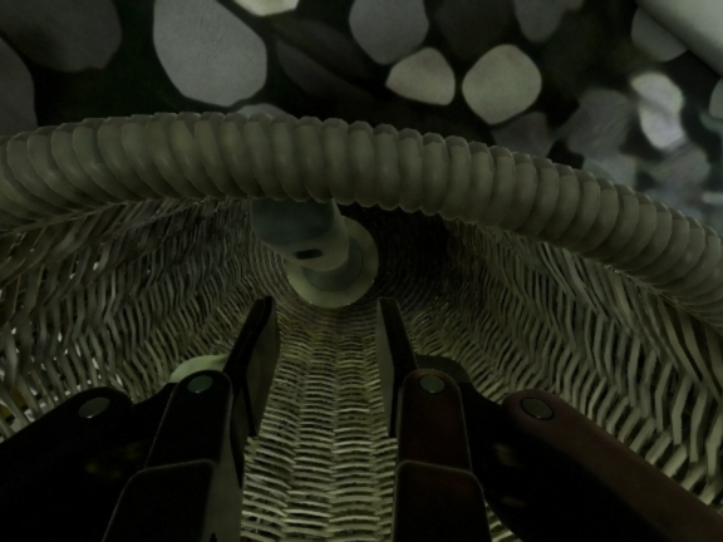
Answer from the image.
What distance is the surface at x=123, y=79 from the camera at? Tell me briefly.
I'd say 256 mm.
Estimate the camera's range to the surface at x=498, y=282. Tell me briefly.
Maybe 250 mm.
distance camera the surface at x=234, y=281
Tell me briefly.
Depth: 315 mm.
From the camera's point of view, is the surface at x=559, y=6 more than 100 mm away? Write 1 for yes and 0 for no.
1
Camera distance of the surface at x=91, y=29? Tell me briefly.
Somewhere near 242 mm.
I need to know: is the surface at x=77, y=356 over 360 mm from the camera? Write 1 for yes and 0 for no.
0
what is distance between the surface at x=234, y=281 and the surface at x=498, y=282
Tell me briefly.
It's about 226 mm.
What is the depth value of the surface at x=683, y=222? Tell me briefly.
About 53 mm.
